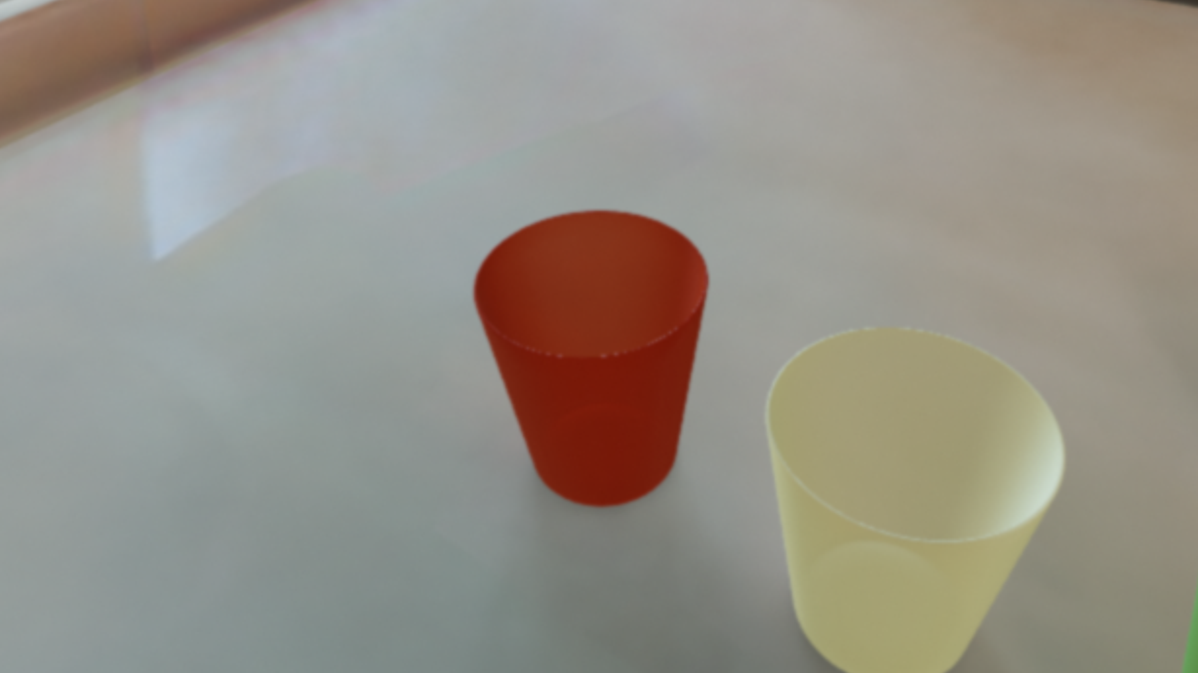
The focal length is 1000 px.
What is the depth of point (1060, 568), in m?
0.32
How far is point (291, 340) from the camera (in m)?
0.43
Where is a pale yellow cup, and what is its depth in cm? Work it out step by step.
Location: (919, 416)
Edge pixels: (803, 629), (969, 344)
Apparent span = √((969 − 803)² + (629 − 344)²) = 330 px
Real span ≈ 9.7 cm
Depth = focal length × real span / apparent span = 1000 × 9.7 / 330 = 29.4 cm
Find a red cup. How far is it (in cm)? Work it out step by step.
Location: (586, 279)
Edge pixels: (564, 214), (662, 481)
Apparent span = √((662 − 564)² + (481 − 214)²) = 284 px
Real span ≈ 10.0 cm
Depth = focal length × real span / apparent span = 1000 × 10.0 / 284 = 35.2 cm
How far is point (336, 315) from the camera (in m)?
0.45
